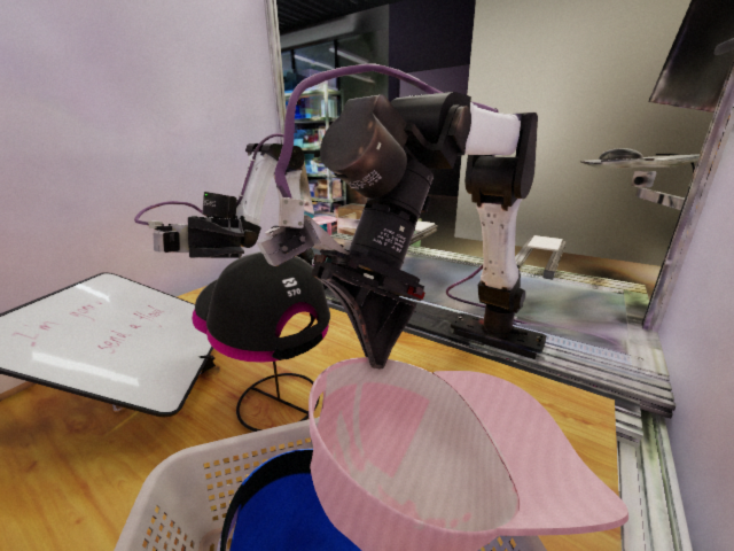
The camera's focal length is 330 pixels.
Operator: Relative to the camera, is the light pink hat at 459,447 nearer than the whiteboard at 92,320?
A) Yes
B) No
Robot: A)
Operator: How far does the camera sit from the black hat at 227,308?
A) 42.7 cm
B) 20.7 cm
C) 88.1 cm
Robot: A)
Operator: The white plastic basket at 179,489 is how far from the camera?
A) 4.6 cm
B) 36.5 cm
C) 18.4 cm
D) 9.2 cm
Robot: B)
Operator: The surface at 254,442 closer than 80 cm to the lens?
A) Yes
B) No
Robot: A)
